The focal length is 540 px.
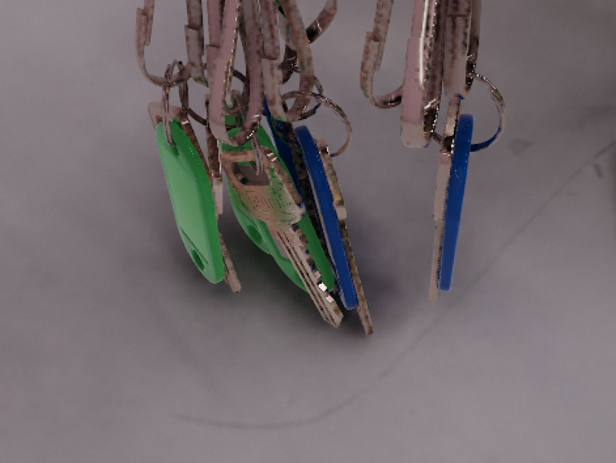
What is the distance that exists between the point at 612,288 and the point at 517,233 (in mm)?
28

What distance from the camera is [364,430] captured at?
0.396ft

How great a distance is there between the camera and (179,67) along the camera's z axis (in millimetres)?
118

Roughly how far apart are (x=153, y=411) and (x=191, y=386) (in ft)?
0.036

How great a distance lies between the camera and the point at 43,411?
131mm

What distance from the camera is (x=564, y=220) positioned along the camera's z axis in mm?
157

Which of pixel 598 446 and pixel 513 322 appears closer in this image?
pixel 598 446

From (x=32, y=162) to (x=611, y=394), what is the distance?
0.195 meters

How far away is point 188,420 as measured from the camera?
0.126 metres

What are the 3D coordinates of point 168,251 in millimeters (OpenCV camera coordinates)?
(-43, 7, 163)

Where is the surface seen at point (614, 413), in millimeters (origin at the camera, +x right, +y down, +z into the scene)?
(68, 41, 119)

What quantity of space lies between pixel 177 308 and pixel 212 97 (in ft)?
0.242

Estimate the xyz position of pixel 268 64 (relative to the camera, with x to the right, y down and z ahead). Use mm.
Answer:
(-7, -28, 97)

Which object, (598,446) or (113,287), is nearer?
(598,446)

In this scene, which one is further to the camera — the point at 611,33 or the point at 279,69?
the point at 611,33

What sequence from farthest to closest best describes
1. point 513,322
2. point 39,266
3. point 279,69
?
1. point 39,266
2. point 513,322
3. point 279,69

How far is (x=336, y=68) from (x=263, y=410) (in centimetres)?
13.8

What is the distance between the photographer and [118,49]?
9.56 inches

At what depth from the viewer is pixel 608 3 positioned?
0.226m

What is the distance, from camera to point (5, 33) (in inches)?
10.35

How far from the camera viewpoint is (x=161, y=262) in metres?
0.160

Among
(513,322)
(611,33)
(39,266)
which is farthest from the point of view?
(611,33)

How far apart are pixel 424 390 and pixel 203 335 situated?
0.059 m
